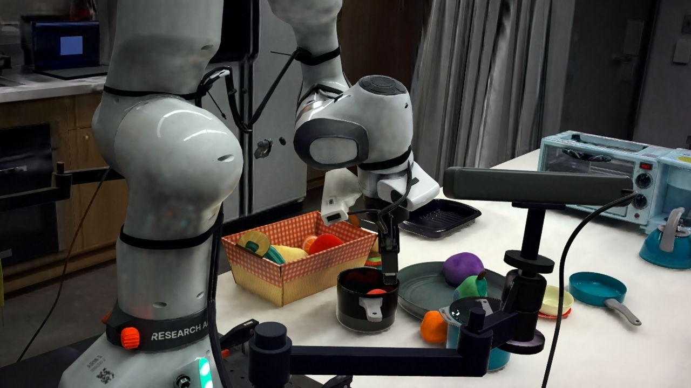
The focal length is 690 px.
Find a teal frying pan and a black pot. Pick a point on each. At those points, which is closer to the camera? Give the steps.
Teal frying pan: at (608, 296), depth ≈ 135.9 cm
Black pot: at (354, 308), depth ≈ 119.9 cm
Compare the depths: 119.9 < 135.9
Closer to the camera: black pot
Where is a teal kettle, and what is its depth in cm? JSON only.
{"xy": [662, 251], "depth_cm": 158.6}
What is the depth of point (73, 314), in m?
2.759
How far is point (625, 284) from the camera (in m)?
1.487
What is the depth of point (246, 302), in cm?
130.5
